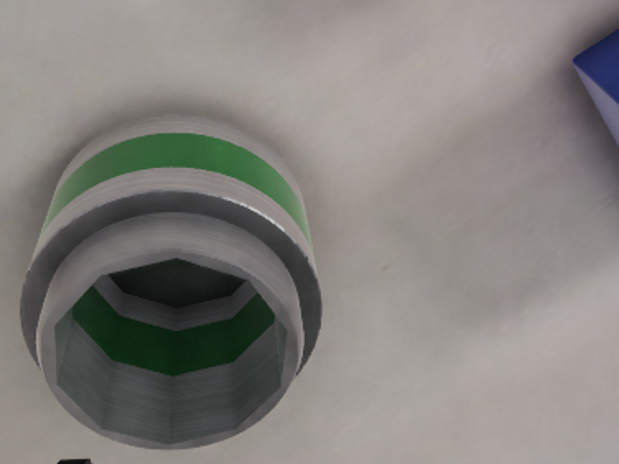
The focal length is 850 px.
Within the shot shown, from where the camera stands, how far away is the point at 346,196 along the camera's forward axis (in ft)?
0.59

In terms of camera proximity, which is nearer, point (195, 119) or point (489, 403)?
point (195, 119)

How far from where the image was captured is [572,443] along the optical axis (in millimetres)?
226

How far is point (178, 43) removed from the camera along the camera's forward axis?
159 mm

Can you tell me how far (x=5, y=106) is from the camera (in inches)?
6.40

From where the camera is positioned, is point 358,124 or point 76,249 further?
point 358,124

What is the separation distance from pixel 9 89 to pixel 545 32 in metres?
0.10

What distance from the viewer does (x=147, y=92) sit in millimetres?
164

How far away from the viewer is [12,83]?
0.16 m

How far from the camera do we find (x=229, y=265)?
13.3 centimetres

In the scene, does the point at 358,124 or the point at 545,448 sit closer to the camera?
the point at 358,124

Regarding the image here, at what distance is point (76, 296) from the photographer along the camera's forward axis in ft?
0.44

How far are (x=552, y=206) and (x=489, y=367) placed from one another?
46 mm

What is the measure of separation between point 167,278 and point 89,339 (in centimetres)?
2.6

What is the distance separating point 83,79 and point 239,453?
0.10 m

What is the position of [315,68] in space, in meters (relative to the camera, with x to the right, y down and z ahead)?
(0.001, -0.032, 0.165)

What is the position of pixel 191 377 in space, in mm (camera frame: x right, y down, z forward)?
(-23, 28, 165)
